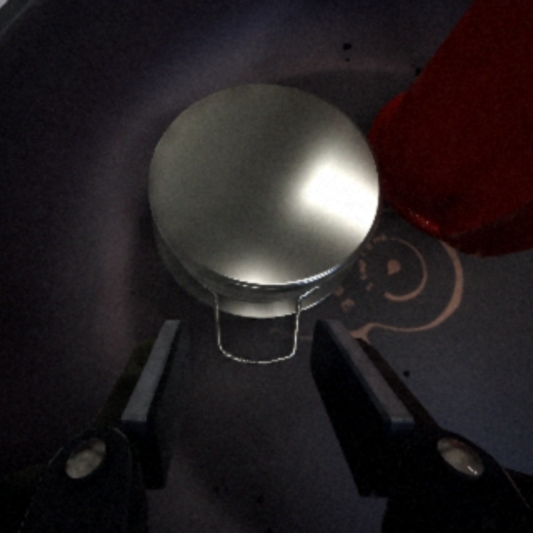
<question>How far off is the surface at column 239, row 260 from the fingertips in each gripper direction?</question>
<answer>0.2 in left, 1.1 in up and 0.2 in forward.</answer>
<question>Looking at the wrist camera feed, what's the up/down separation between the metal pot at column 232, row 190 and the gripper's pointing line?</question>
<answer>Move 1.9 in up.</answer>
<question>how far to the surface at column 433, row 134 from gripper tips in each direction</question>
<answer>It's 2.6 in right, 2.7 in up and 1.2 in forward.</answer>
